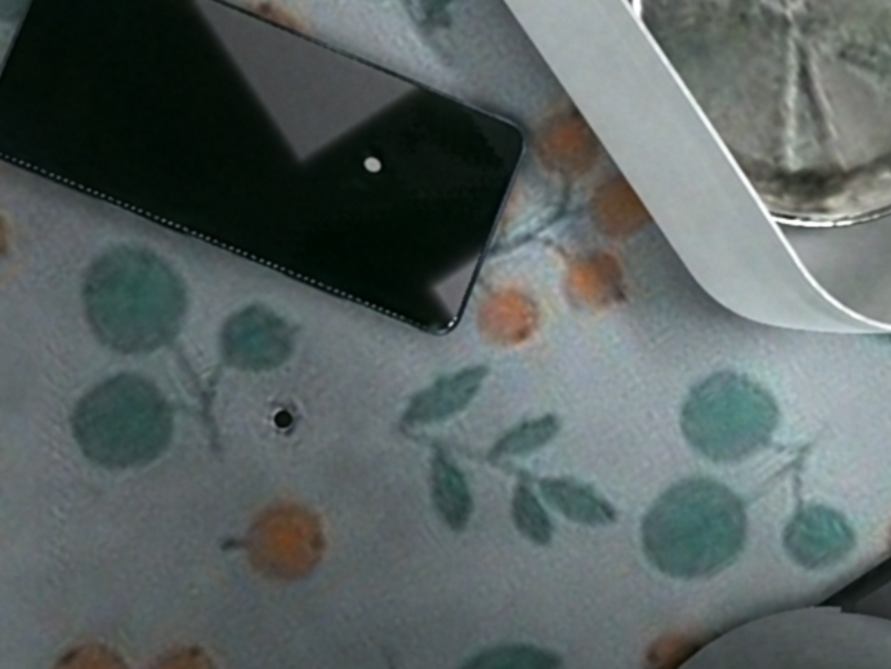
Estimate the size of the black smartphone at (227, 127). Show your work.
Actual size ≈ 16.0 cm
Edges: (11, 39), (493, 236)
Size in the image = √((493 - 11)² + (236 - 39)²) = 521 px
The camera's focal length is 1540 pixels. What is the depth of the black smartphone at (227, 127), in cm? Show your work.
Depth = focal length · actual size / size in the image = 1540 · 16.0 / 521 = 47.3 cm
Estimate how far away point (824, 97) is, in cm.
50.2
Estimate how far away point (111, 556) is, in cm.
47.4
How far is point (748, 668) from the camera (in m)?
0.456
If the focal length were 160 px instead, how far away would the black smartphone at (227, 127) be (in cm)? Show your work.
Depth = focal length · actual size / size in the image = 160 · 16.0 / 521 = 4.9 cm
